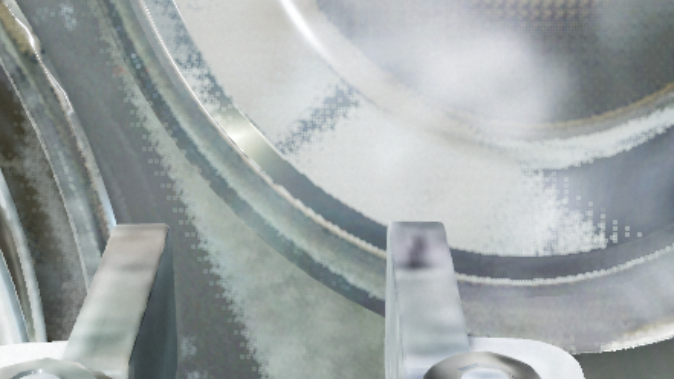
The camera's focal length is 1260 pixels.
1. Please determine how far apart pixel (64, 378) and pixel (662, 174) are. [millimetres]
~128 mm
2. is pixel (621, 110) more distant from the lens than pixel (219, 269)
no
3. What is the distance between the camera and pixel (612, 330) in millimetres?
~213 mm
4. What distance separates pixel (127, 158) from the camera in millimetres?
~282 mm
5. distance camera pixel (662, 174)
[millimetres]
~215 mm
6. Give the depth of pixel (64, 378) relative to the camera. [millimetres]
~118 mm
